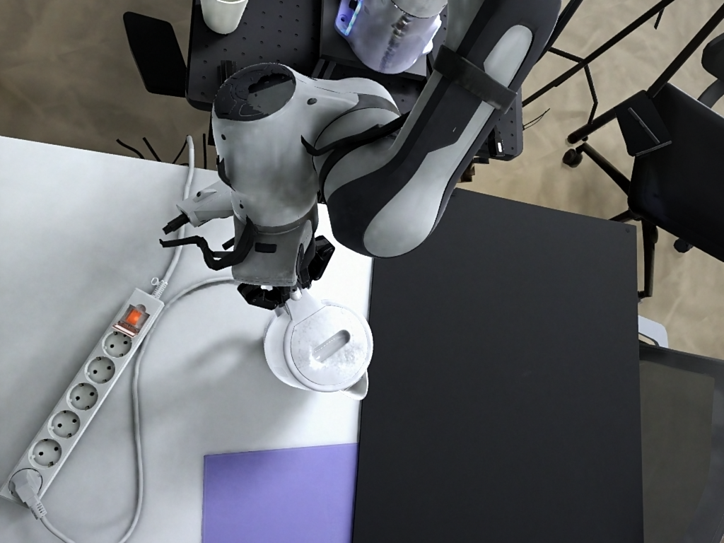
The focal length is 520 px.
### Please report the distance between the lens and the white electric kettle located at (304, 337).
~0.668 m

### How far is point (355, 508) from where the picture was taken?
~0.855 m

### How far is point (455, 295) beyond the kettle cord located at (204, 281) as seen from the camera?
~0.146 m

